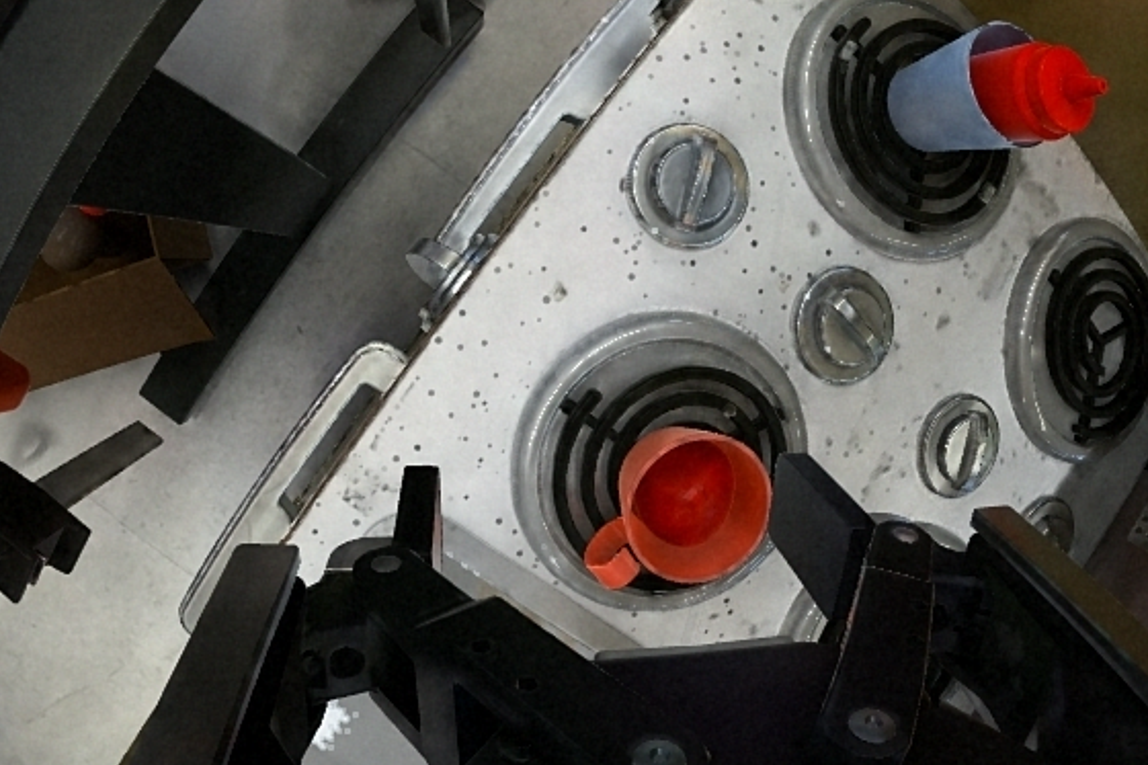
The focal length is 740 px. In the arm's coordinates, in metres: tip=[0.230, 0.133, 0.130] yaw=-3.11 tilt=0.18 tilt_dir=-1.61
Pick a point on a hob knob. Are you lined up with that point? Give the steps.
Hob knob: pixel (853, 329)
Going straight down, the gripper lands at: (540, 381)
Error right in the picture: about 0.134 m
Error up in the picture: about 0.023 m
Picture right, in the arm's axes = (cos(yaw), sin(yaw)) = (cos(-3.11), sin(-3.11)) = (-1.000, -0.032)
Picture up, in the arm's axes = (-sin(yaw), cos(yaw)) = (0.032, -1.000)
Move = error right * picture right + error up * picture up = 0.134 * (-1.000, -0.032) + 0.023 * (0.032, -1.000) = (-0.133, -0.027) m
New position = tip + move = (0.230, 0.133) + (-0.133, -0.027) = (0.097, 0.106) m
Length of the move = sqrt((-0.133)^2 + (-0.027)^2) = 0.136 m
Lined up (within 0.02 m)? 0.136 >= 0.02, so no
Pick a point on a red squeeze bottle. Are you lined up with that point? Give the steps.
Red squeeze bottle: pixel (1042, 91)
Going straight down, the gripper lands at: (540, 381)
Error right in the picture: about 0.159 m
Error up in the picture: about 0.112 m
Picture right, in the arm's axes = (cos(yaw), sin(yaw)) = (cos(-3.11), sin(-3.11)) = (-1.000, -0.032)
Picture up, in the arm's axes = (-sin(yaw), cos(yaw)) = (0.032, -1.000)
Move = error right * picture right + error up * picture up = 0.159 * (-1.000, -0.032) + 0.112 * (0.032, -1.000) = (-0.155, -0.117) m
New position = tip + move = (0.230, 0.133) + (-0.155, -0.117) = (0.075, 0.016) m
Length of the move = sqrt((-0.155)^2 + (-0.117)^2) = 0.194 m
Lined up (within 0.02 m)? 0.194 >= 0.02, so no
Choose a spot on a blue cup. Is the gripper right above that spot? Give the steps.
Blue cup: pixel (939, 103)
Going straight down, the gripper lands at: (540, 381)
Error right in the picture: about 0.151 m
Error up in the picture: about 0.114 m
Picture right, in the arm's axes = (cos(yaw), sin(yaw)) = (cos(-3.11), sin(-3.11)) = (-1.000, -0.032)
Picture up, in the arm's axes = (-sin(yaw), cos(yaw)) = (0.032, -1.000)
Move = error right * picture right + error up * picture up = 0.151 * (-1.000, -0.032) + 0.114 * (0.032, -1.000) = (-0.147, -0.119) m
New position = tip + move = (0.230, 0.133) + (-0.147, -0.119) = (0.083, 0.014) m
Length of the move = sqrt((-0.147)^2 + (-0.119)^2) = 0.189 m
Lined up (within 0.02 m)? 0.189 >= 0.02, so no
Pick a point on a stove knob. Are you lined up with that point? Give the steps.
Stove knob: pixel (679, 171)
Going straight down, the gripper lands at: (540, 381)
Error right in the picture: about 0.057 m
Error up in the picture: about 0.085 m
Picture right, in the arm's axes = (cos(yaw), sin(yaw)) = (cos(-3.11), sin(-3.11)) = (-1.000, -0.032)
Picture up, in the arm's axes = (-sin(yaw), cos(yaw)) = (0.032, -1.000)
Move = error right * picture right + error up * picture up = 0.057 * (-1.000, -0.032) + 0.085 * (0.032, -1.000) = (-0.054, -0.087) m
New position = tip + move = (0.230, 0.133) + (-0.054, -0.087) = (0.176, 0.046) m
Length of the move = sqrt((-0.054)^2 + (-0.087)^2) = 0.102 m
Lined up (within 0.02 m)? 0.102 >= 0.02, so no
